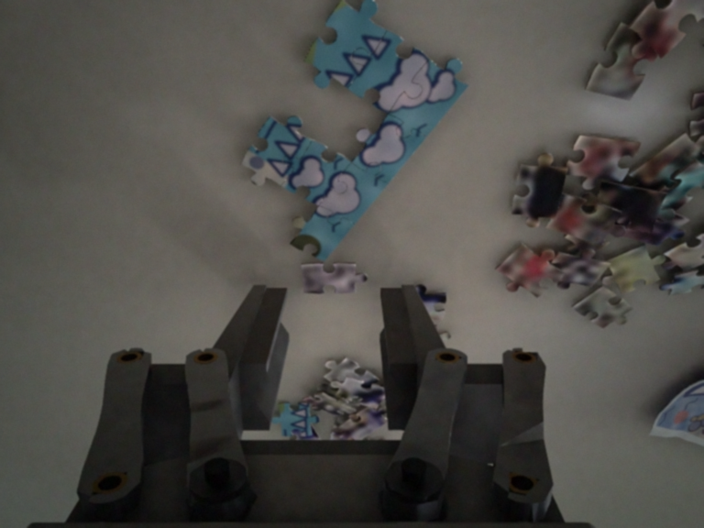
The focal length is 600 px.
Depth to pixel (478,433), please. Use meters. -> around 0.152 metres
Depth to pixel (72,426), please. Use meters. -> around 0.291 metres
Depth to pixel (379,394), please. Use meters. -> around 0.260 metres
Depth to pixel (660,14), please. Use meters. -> around 0.158 metres
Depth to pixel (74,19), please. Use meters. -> around 0.163 metres
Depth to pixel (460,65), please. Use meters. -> around 0.170 metres
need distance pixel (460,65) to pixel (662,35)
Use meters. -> around 0.054 metres
